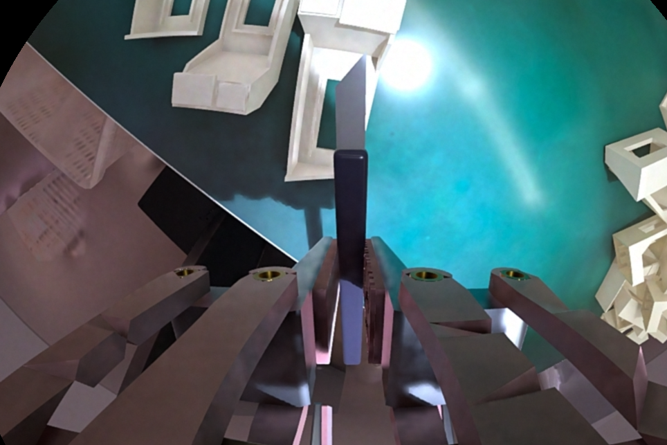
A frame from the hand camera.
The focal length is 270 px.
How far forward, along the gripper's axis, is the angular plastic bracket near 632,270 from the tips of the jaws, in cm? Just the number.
7
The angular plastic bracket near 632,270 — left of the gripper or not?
No.
